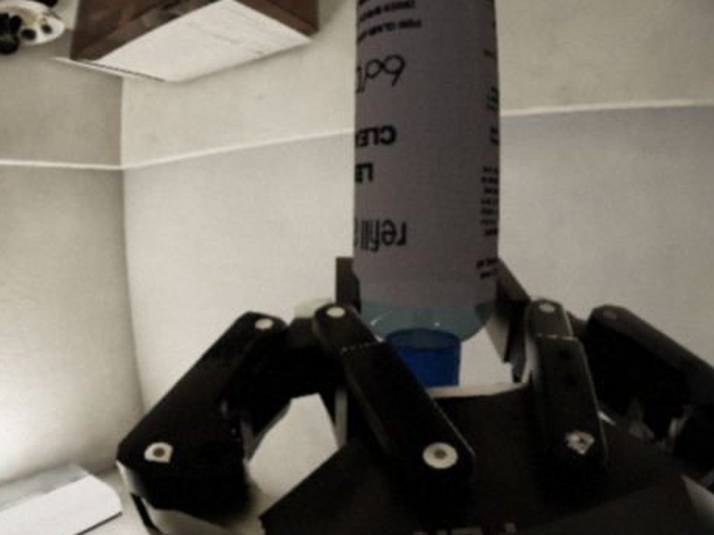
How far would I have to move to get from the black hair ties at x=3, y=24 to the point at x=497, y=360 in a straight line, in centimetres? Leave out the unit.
49.1
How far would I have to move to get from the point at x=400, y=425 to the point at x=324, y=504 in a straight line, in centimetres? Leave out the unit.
1.9
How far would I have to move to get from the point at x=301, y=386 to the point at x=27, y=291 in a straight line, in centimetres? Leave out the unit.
44.6
